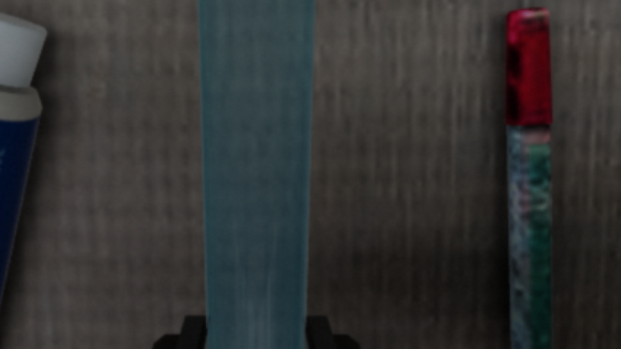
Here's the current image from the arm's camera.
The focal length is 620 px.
**Question:** please estimate depth for the spot at pixel column 183, row 124
Use a full sentence.
**Answer:** The range from the camera to the spot at pixel column 183, row 124 is 9.7 inches.

**Question:** Camera-to-spot at pixel column 177, row 171 range? Use a full sentence.
**Answer:** Measured from the camera, the spot at pixel column 177, row 171 is 9.8 inches away.

**Question:** Tell me the distance between the camera and the spot at pixel column 12, row 211. Use a full sentence.
**Answer:** The depth at the spot at pixel column 12, row 211 is 8.9 inches.

**Question:** The spot at pixel column 91, row 263 is how far from the camera? Use a full sentence.
**Answer:** In this image, the depth of the spot at pixel column 91, row 263 is roughly 9.9 inches.

**Question:** Is it the spot at pixel column 344, row 146 or the spot at pixel column 13, row 155 that's closer to the camera? Use a full sentence.
**Answer:** Of the spot at pixel column 344, row 146 and the spot at pixel column 13, row 155, nearest the camera position is the spot at pixel column 13, row 155.

**Question:** Depth of the spot at pixel column 195, row 219 from the viewer? Use a full sentence.
**Answer:** Along the camera's viewing axis, the spot at pixel column 195, row 219 is 9.9 inches out.

